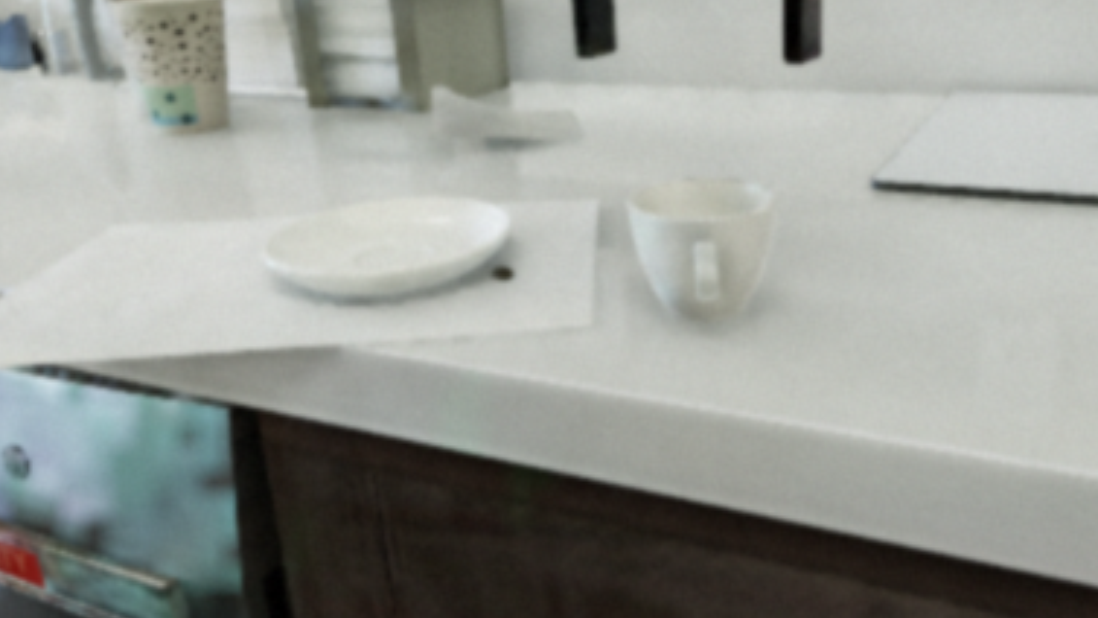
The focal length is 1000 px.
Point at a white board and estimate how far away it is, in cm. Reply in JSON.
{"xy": [1014, 150], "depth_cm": 64.6}
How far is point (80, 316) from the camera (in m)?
0.45
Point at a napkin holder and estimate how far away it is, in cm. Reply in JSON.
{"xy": [449, 36], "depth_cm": 91.7}
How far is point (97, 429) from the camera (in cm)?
50.0
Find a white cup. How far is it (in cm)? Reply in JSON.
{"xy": [717, 225], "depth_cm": 38.9}
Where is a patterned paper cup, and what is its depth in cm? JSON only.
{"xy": [187, 30], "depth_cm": 81.9}
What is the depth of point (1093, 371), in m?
0.36
